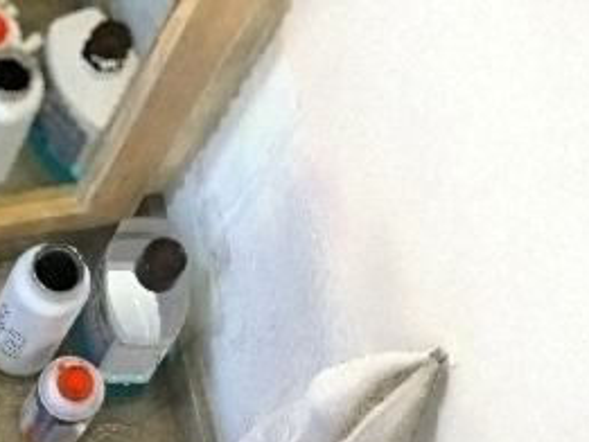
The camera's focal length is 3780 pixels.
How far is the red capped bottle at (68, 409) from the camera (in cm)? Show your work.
True size ≈ 6.5 cm
Edges: (33, 386), (90, 423)
Apparent size = sqrt((90 - 33)^2 + (423 - 386)^2) = 68 px
Depth = focal length * true size / apparent size = 3780 * 6.5 / 68 = 361.3 cm
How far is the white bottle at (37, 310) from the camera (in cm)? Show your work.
True size ≈ 7.1 cm
Edges: (2, 292), (69, 327)
Apparent size = sqrt((69 - 2)^2 + (327 - 292)^2) = 76 px
Depth = focal length * true size / apparent size = 3780 * 7.1 / 76 = 353.1 cm
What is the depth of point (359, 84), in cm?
305.2
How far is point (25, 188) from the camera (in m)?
3.552
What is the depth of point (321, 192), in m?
3.202
